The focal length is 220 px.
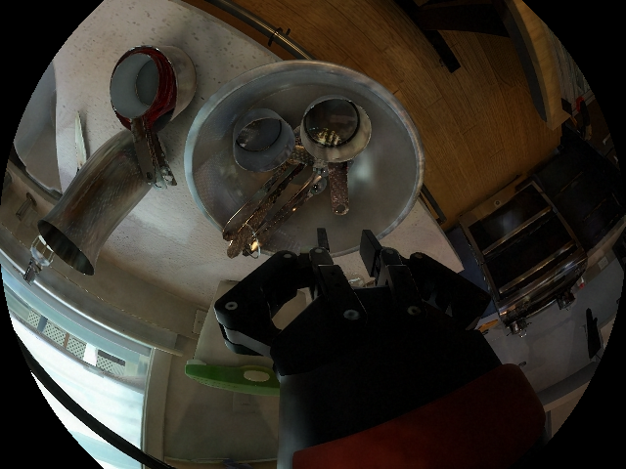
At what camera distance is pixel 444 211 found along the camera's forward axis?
151.8cm

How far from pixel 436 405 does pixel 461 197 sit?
1.815m

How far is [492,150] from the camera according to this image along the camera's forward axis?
106.2 centimetres

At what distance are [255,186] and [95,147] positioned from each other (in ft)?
0.863

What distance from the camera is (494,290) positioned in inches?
40.38

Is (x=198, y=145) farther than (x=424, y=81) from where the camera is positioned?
No

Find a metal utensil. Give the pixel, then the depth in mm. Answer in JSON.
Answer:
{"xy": [269, 149], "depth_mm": 198}

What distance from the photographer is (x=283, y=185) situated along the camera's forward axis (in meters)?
0.203

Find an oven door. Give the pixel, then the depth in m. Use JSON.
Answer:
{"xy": [508, 278], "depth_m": 0.972}

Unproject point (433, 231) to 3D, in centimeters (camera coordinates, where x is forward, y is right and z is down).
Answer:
(32.1, 20.1, -0.6)

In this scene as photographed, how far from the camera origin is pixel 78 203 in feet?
0.325

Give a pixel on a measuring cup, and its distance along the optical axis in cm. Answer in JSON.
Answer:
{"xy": [335, 126], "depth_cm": 17.4}

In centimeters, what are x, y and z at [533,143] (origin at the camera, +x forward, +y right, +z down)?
(92.8, 169.7, -70.4)

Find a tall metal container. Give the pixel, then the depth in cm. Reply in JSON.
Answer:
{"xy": [108, 194], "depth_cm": 12.6}

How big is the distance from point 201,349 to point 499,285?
1576mm

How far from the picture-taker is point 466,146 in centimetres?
107.2

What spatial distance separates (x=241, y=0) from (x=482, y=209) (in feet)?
6.569

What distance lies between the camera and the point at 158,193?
0.255 m

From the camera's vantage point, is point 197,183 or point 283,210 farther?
point 283,210

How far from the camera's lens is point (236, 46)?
0.132m

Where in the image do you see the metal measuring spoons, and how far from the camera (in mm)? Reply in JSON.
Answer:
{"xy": [236, 231], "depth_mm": 204}
